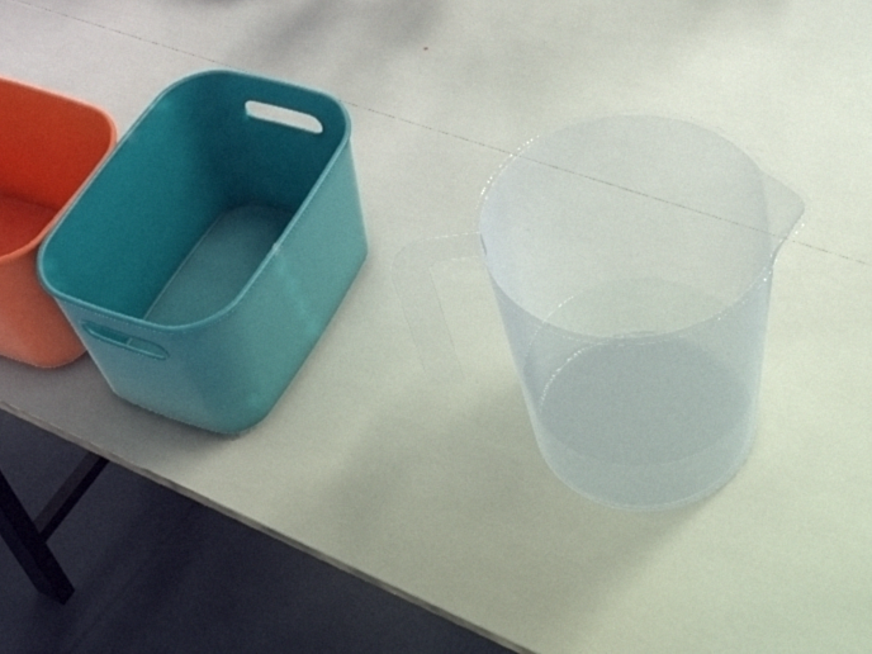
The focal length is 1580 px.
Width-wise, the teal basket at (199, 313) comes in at 0.2 m.
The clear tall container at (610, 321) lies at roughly 1.2 m from the camera.
